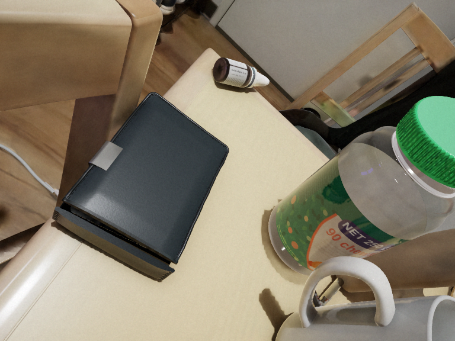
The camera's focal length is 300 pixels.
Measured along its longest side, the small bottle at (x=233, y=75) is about 44 mm.
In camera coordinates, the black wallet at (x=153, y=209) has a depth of 198 mm.
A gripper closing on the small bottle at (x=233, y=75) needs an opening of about 25 mm.
